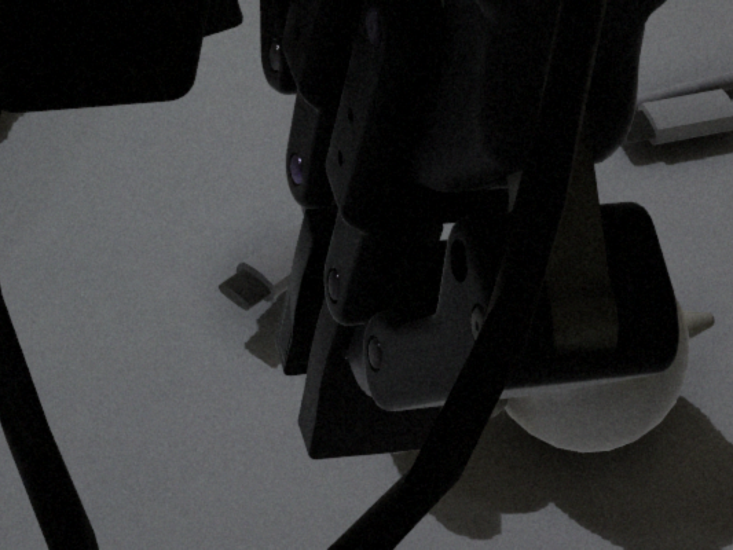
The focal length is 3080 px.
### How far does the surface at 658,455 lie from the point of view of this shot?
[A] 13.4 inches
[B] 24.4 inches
[B] 24.4 inches

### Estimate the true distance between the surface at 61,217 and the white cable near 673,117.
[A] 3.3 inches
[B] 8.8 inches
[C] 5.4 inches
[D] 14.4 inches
[C] 5.4 inches

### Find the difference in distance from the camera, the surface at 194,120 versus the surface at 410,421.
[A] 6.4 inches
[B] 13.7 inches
[A] 6.4 inches

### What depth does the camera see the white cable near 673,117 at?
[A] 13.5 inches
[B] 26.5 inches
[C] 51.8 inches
[B] 26.5 inches

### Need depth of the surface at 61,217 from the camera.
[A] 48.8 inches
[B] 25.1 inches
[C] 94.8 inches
[B] 25.1 inches

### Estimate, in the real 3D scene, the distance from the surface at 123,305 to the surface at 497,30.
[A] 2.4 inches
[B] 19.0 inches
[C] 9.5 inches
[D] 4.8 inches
[C] 9.5 inches

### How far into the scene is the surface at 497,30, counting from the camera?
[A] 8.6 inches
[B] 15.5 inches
[B] 15.5 inches

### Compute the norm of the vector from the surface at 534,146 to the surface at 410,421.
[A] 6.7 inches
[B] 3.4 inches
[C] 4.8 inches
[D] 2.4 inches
[A] 6.7 inches

